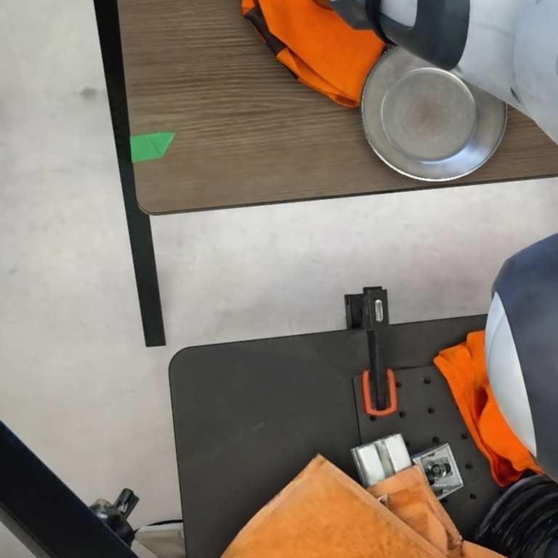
At what distance from the camera does the black orange clamp near [358, 314] appear (centimeters)? Number only.
102.8
what is distance of the spot at pixel [312, 70] to the camera
[centimeters] Number only.
105.6
whether the spot at pixel [184, 171] is farther from the viewer than the spot at pixel [176, 336]
(Y/N)
N
How distant is the spot at pixel [184, 171] from the black orange clamp near [358, 314] (centimeters)? Number only.
20.6
Next: the spot at pixel [159, 95] or the spot at pixel [174, 315], which is closer to the camera?
spot at pixel [159, 95]
Work out how far the spot at pixel [541, 25] is from the camera's viewpoint. [centimeters] Number only.
50.0
the depth at the spot at pixel [6, 104] (centimeters)? Number only.
173.5
Checking: how far is the spot at pixel [159, 95] from the spot at pixel [174, 315] (centimeters)? Number only.
69.9
